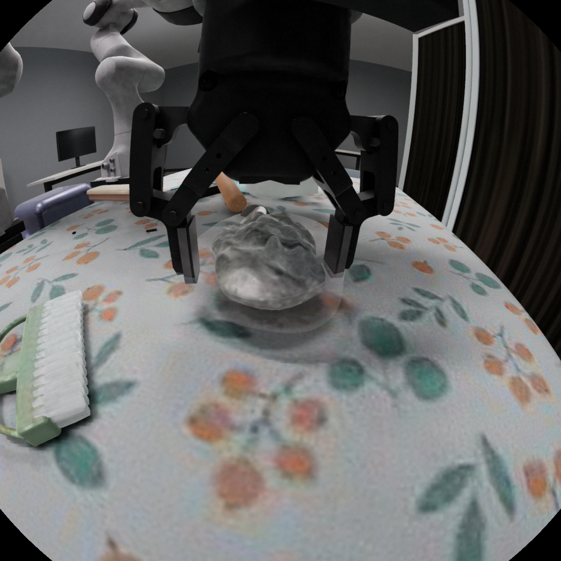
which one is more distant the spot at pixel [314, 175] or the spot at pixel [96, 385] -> the spot at pixel [314, 175]
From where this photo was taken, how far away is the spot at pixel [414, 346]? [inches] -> 5.2 inches
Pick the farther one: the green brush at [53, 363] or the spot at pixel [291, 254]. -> the spot at pixel [291, 254]
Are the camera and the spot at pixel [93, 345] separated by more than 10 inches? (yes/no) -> no
